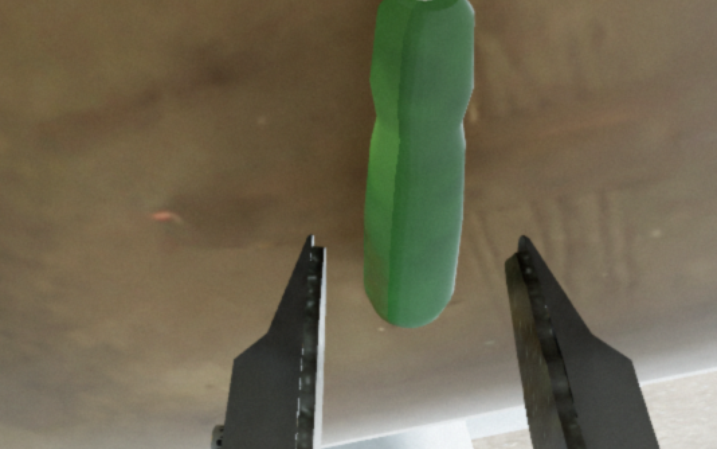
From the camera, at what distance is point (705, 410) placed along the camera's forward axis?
1.393 meters

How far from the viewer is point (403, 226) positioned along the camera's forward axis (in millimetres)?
154

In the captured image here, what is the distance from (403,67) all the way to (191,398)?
18.1 cm

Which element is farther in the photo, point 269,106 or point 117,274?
point 117,274

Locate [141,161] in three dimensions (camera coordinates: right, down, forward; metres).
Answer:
(-0.054, -0.016, 0.169)

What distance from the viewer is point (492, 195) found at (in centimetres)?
17.9

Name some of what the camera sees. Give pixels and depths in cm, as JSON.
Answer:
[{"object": "green handled screwdriver", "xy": [416, 252], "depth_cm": 15.9}]

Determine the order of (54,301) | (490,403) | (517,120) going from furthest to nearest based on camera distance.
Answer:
(490,403) → (54,301) → (517,120)

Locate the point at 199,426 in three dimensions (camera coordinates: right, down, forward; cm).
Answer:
(-6.4, 8.1, 28.1)

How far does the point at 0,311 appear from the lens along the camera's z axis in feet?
0.711

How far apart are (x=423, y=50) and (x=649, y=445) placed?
0.239ft

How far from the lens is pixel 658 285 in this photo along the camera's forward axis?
20.9 centimetres

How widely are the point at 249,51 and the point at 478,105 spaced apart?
53 millimetres

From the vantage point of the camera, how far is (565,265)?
0.201 meters

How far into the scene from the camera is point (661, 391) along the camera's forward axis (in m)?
1.335

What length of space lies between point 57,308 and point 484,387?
15.3cm

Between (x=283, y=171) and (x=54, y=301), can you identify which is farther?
(x=54, y=301)

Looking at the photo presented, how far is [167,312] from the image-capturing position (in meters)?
0.218
